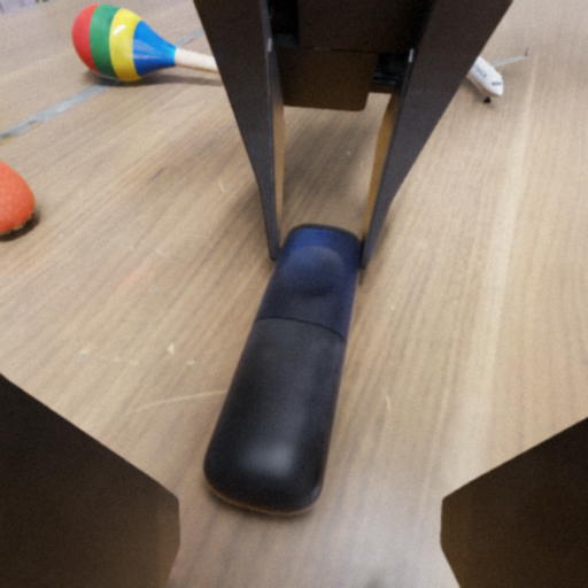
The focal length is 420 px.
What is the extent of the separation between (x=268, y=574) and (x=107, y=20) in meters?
0.40

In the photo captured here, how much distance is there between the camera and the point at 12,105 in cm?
35.2

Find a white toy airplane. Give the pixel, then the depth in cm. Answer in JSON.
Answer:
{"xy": [484, 70], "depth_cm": 35.5}

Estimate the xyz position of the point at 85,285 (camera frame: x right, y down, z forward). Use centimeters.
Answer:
(-10.5, -0.4, 21.1)

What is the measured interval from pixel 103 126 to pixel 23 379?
0.750 feet

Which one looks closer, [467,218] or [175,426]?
[175,426]

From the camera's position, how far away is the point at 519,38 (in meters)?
0.49

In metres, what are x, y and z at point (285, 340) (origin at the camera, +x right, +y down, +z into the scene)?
(-0.003, 0.018, 0.161)

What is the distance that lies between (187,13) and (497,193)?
48.7 centimetres

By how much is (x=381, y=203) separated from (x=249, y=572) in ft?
0.46

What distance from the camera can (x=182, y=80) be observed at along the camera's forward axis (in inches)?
15.39

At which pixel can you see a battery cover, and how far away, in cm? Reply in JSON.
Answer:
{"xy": [255, 470], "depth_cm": 13.1}

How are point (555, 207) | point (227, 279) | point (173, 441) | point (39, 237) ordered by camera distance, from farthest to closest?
point (555, 207)
point (39, 237)
point (227, 279)
point (173, 441)

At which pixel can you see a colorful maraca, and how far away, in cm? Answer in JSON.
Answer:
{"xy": [109, 54], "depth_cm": 35.1}

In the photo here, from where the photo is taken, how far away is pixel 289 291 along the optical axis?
180 mm

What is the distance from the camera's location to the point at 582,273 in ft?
0.72

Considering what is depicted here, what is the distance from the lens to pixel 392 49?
15.8 cm

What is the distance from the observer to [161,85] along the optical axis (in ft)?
1.26

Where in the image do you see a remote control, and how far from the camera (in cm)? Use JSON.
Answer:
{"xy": [324, 271], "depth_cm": 19.2}

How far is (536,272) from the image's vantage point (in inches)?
8.66

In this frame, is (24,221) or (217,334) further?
(24,221)
